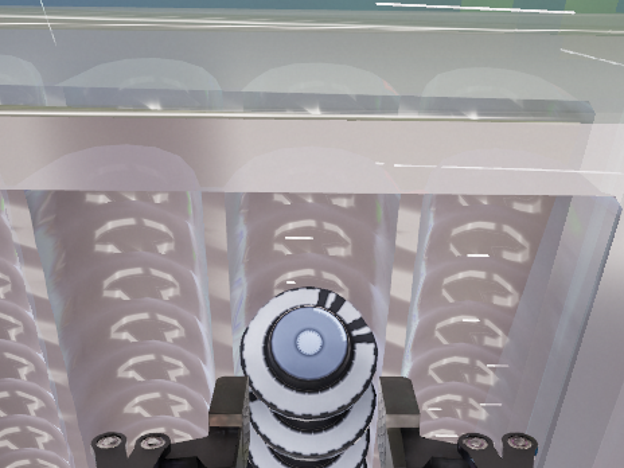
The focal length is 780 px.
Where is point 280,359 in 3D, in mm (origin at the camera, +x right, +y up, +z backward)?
(-9, -36, -223)

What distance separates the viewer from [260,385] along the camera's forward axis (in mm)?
226

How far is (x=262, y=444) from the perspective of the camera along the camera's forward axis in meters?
0.249

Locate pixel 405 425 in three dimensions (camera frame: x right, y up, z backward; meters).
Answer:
(0.021, -0.043, -0.175)

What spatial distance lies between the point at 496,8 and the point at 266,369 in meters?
0.118

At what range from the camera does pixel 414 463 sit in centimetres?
16.2

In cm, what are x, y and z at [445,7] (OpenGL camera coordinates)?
(3.4, 5.7, -19.6)

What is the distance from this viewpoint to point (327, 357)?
224 mm

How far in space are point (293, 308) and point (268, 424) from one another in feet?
0.117

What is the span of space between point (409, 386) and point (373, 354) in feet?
0.148

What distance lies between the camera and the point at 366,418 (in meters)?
0.237

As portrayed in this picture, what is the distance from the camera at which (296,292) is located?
0.784 ft

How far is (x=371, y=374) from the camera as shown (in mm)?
229

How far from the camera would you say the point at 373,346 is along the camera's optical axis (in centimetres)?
23.2

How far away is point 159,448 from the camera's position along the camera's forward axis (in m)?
0.161
